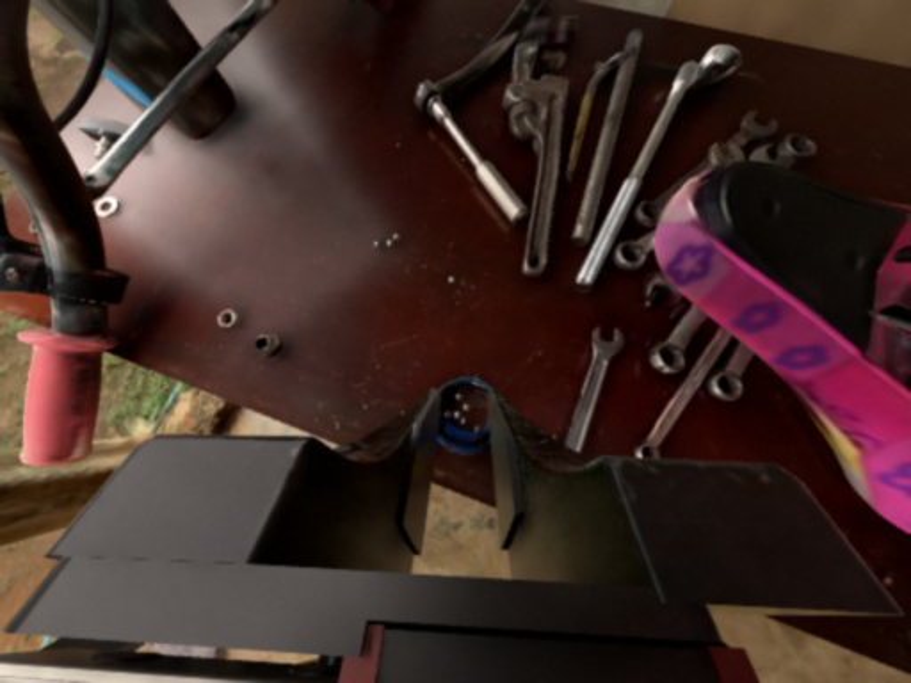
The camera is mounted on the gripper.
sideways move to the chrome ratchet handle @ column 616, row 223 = right by 9.9 cm
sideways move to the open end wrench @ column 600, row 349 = right by 8.6 cm
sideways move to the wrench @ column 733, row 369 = right by 16.5 cm
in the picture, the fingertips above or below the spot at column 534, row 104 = below
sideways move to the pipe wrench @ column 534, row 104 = right by 4.5 cm
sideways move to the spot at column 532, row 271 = right by 4.3 cm
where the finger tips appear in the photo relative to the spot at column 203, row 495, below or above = above
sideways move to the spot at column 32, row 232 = left by 32.1 cm
